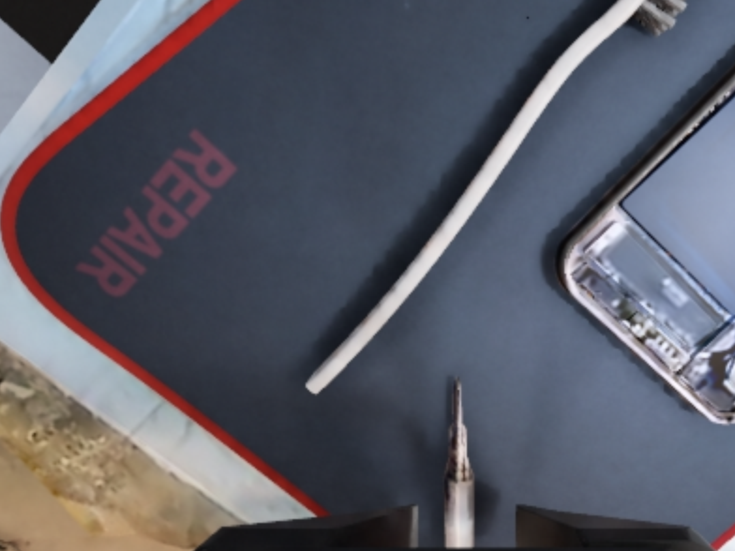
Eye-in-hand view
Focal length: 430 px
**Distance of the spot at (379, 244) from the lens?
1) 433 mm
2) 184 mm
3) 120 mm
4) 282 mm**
3)

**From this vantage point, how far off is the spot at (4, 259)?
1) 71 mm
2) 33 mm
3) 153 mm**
3)

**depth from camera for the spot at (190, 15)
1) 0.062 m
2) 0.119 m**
2)

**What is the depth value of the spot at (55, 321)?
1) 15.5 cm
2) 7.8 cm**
1)

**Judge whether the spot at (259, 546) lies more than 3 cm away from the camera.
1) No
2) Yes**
2)

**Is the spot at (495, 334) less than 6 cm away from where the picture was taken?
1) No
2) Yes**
1)

